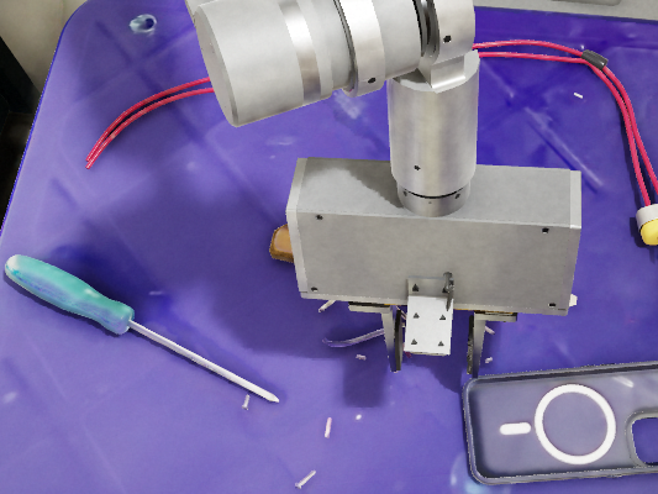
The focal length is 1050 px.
**how far away is the clear phone case @ (503, 426) from the camera in this shot
Report lengths in inches.**
29.4 inches

**How far does the camera sit from the green handled screwdriver @ (115, 320) in inches?**
31.3 inches

**is pixel (590, 460) more distant from the lens than pixel (487, 30)
Yes or no?**
no

**Calculate the distance from pixel (26, 6) to pixel (473, 345). Report lengths in inches.**
51.3 inches

**Work out which of pixel (332, 74) and pixel (152, 230) is closer to the camera.**
pixel (332, 74)

**Depth reading at pixel (26, 6) in inches?**
69.0 inches

